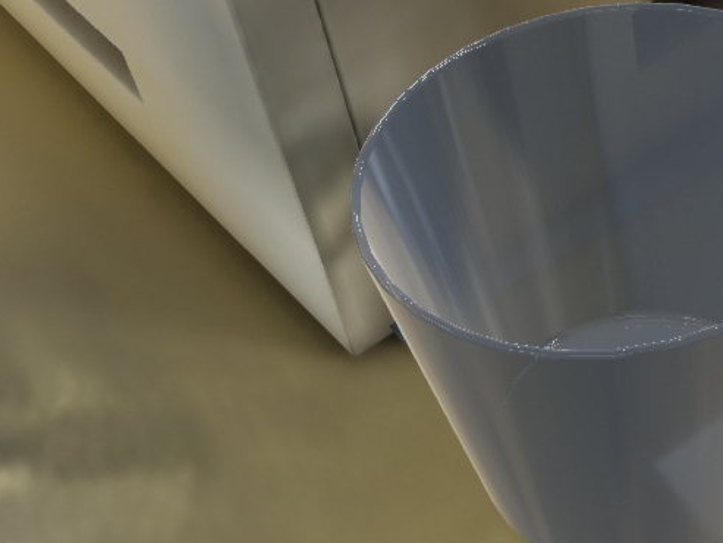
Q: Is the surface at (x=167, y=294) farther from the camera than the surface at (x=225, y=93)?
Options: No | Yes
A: Yes
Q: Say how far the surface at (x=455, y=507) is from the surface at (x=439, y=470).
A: 5 mm
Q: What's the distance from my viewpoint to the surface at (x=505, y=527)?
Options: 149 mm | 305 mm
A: 149 mm
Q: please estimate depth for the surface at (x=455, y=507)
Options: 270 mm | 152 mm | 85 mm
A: 152 mm
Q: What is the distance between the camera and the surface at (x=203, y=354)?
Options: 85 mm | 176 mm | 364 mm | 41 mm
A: 176 mm
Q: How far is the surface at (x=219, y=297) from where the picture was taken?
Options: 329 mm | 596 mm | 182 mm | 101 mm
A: 182 mm
